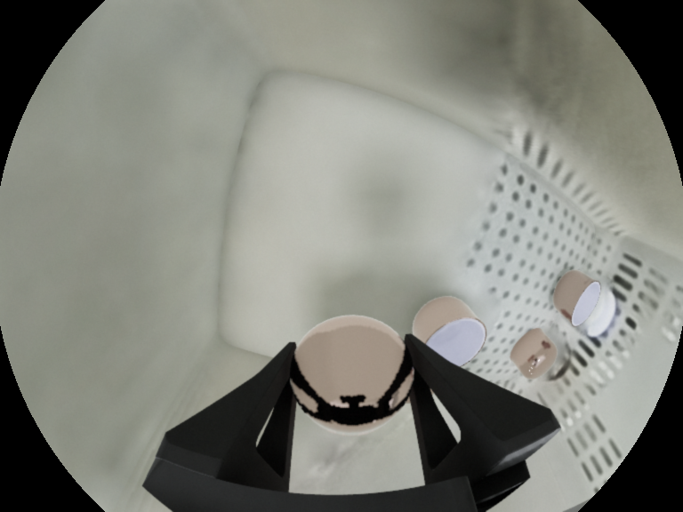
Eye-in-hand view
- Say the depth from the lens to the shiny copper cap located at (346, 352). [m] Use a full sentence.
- From the lens, the shiny copper cap located at (346, 352) is about 0.086 metres away.
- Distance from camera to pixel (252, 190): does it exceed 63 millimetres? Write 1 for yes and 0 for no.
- 1
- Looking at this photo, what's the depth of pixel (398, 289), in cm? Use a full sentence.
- From where the picture was taken, pixel (398, 289) is about 18.6 centimetres away.
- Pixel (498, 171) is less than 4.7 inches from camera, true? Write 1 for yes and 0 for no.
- 0
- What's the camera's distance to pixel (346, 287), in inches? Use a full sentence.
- The camera sees pixel (346, 287) at a depth of 7.2 inches.
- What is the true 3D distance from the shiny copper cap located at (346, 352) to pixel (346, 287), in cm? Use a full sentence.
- The real-world distance between the shiny copper cap located at (346, 352) and pixel (346, 287) is approximately 9.8 centimetres.
